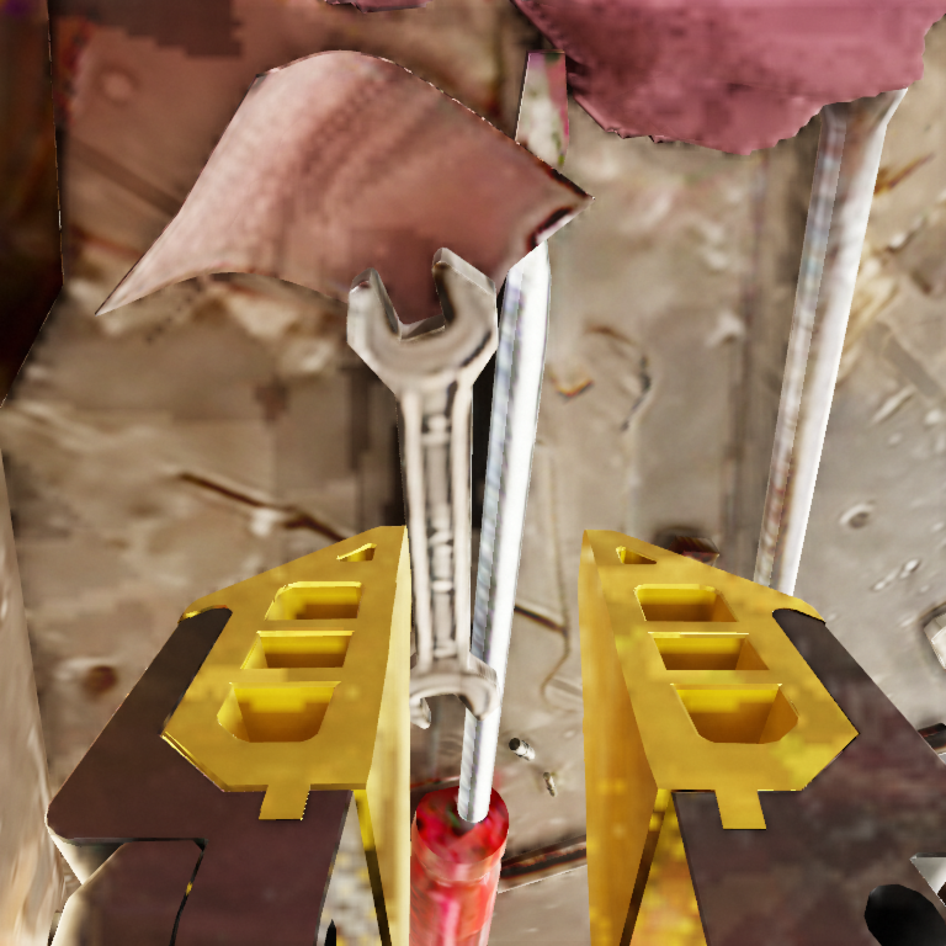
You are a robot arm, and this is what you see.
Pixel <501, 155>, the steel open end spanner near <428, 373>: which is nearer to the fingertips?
steel open end spanner near <428, 373>
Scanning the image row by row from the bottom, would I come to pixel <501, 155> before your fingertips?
no
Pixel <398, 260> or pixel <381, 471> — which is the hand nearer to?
pixel <381, 471>
